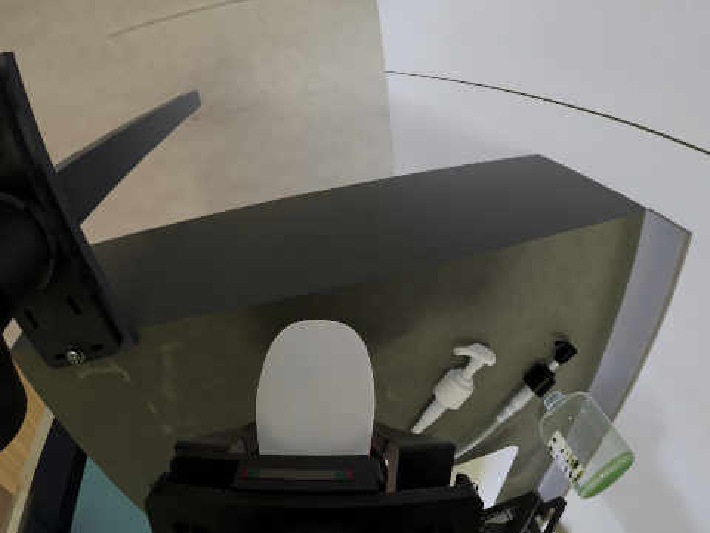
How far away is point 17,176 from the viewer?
0.157 meters

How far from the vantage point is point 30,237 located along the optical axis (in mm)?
159

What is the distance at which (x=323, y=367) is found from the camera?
0.174 meters

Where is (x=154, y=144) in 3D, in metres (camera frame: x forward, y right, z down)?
(0.442, -0.254, -0.156)

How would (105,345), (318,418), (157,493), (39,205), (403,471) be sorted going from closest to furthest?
(157,493) < (403,471) < (318,418) < (39,205) < (105,345)

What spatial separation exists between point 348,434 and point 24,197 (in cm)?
20.7

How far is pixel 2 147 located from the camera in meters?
0.146

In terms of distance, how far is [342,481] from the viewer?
4.18 inches

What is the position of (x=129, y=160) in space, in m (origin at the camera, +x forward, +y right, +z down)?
(0.348, -0.229, -0.109)

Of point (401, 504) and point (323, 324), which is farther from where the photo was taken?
point (323, 324)

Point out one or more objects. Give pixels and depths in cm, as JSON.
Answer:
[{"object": "clear soap bottle", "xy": [590, 459], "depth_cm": 30.9}]

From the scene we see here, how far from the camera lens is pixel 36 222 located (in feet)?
0.540

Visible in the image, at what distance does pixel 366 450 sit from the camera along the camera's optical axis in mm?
150

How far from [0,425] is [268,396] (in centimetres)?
11.4

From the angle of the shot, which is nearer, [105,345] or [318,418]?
[318,418]

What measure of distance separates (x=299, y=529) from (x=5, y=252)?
0.177 meters

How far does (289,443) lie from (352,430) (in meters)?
0.025

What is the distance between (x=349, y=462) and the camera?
0.117m
